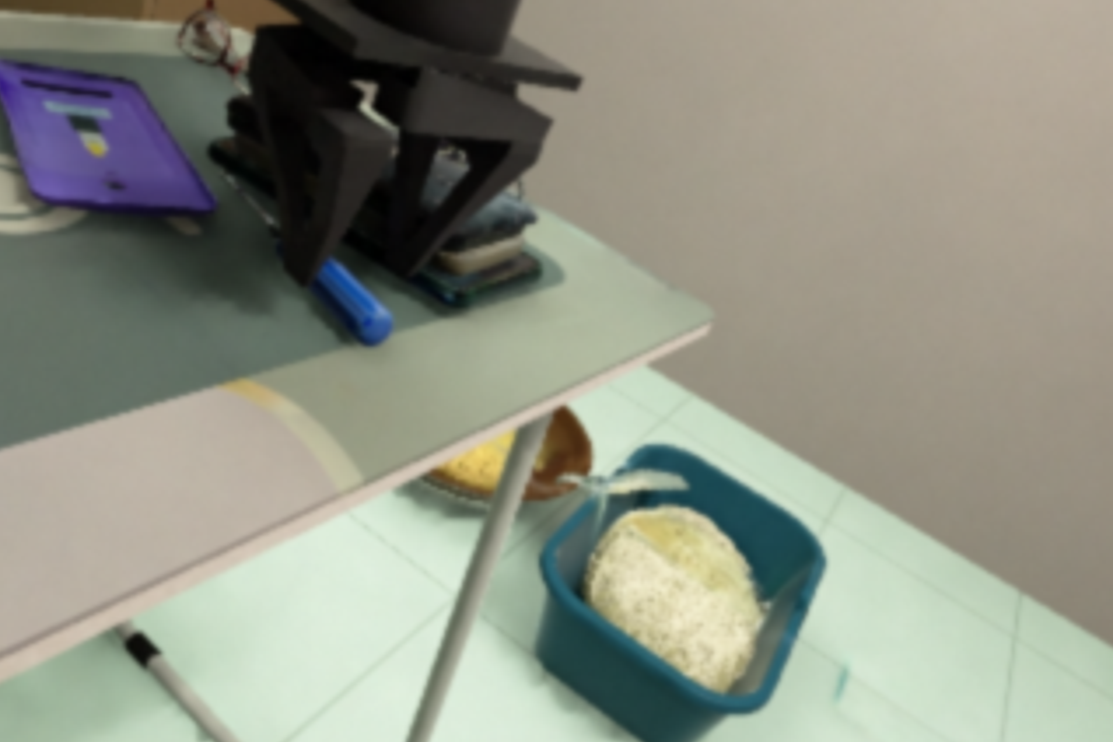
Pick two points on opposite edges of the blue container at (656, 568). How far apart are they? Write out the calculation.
Physical size ≈ 26.3 cm
Edges: (557, 529), (783, 669)
Apparent size = sqrt((783 - 557)^2 + (669 - 529)^2) = 266 px
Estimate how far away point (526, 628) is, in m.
1.075
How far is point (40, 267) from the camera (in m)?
0.340
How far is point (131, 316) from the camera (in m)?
0.333
